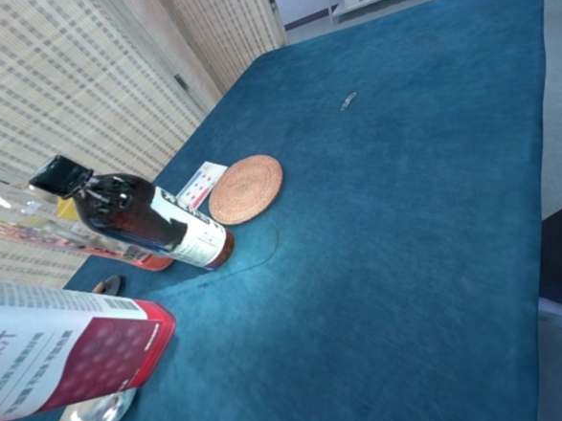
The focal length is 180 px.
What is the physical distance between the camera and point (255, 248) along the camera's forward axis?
267 mm

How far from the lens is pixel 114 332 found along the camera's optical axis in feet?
0.456

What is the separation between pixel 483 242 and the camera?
0.159m

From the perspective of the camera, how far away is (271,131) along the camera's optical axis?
0.404 m

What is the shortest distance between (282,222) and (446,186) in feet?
0.671

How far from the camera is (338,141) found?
11.93 inches

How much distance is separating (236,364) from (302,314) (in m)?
0.090

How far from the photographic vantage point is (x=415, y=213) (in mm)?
196

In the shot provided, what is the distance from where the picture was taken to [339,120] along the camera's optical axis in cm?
32.9

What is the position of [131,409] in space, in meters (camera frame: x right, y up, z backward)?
(-0.180, -0.240, -0.227)

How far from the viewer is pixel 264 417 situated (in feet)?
0.548

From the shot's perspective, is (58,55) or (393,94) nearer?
(393,94)

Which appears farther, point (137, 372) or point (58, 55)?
point (58, 55)

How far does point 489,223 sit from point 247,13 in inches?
34.69

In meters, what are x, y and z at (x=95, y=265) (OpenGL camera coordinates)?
(-0.415, -0.124, -0.429)

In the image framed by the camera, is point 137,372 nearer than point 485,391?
No

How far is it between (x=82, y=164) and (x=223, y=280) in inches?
23.66

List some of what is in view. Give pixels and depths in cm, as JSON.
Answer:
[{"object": "red juice bottle", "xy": [26, 372], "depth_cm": 10.8}, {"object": "round woven coaster", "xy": [247, 183], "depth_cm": 33.7}, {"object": "dark brown bottle", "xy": [143, 212], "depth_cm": 17.6}]
